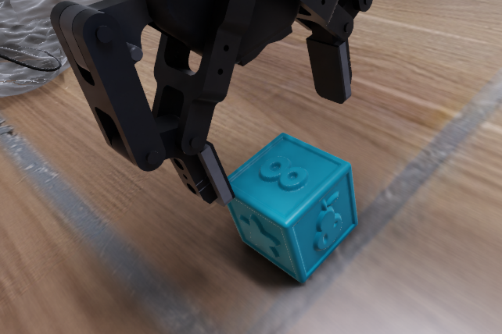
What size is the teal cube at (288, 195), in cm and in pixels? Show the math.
True size ~ 7.5 cm
Opposite edges: (249, 159), (340, 243)
Size in the image = sqrt((340 - 249)**2 + (243 - 159)**2) = 124 px
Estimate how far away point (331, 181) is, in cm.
22.7
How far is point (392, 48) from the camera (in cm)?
42.1
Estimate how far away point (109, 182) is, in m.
0.345
